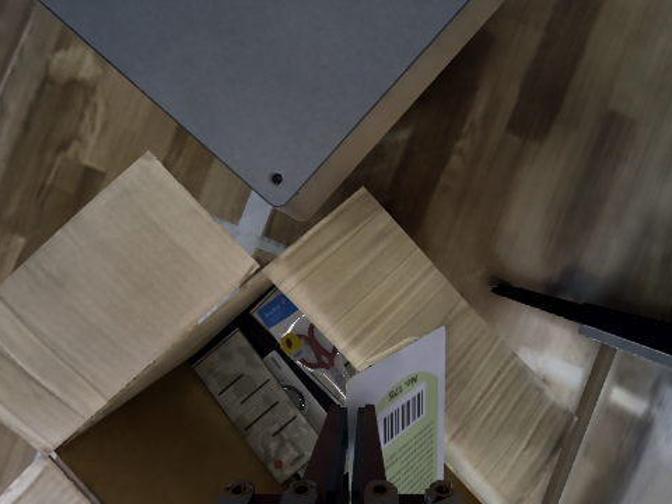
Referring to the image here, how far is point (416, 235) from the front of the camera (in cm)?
77.0

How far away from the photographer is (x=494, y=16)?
2.498 feet

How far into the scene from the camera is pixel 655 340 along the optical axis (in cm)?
34.1

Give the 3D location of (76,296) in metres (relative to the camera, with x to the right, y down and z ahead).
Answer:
(-0.205, 0.035, 0.373)

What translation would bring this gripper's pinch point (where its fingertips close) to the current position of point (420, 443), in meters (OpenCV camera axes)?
(0.040, 0.027, 0.045)

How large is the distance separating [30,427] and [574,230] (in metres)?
0.796

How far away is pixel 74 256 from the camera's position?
370 millimetres

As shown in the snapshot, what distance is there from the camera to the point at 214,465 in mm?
557

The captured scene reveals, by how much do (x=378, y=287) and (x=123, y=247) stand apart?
8.42 inches

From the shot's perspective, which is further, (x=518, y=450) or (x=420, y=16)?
(x=518, y=450)

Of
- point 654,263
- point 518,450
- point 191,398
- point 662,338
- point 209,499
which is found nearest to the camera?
point 662,338

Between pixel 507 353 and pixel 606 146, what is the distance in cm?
55.1

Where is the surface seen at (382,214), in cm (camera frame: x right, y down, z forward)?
(4.5, -3.5, 41.6)

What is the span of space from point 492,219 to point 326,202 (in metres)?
0.294

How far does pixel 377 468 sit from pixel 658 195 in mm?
852

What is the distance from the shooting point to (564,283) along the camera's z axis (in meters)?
0.762

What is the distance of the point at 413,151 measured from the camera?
769 mm

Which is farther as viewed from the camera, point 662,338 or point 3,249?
point 3,249

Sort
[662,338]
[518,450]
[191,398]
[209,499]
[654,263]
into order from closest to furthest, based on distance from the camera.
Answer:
[662,338]
[518,450]
[209,499]
[191,398]
[654,263]

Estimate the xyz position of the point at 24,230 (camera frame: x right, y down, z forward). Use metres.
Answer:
(-0.519, -0.037, 0.793)

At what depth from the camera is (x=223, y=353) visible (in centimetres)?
68.2

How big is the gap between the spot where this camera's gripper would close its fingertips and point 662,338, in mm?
292

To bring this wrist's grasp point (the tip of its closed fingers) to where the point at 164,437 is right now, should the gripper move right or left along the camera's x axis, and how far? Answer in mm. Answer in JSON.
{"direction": "left", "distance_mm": 201}

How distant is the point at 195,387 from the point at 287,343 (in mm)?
147

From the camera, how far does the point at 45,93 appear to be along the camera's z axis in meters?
0.789

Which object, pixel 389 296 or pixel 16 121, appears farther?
pixel 16 121

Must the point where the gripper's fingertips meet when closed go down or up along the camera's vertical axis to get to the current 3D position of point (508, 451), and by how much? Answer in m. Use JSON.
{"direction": "down", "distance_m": 0.104}
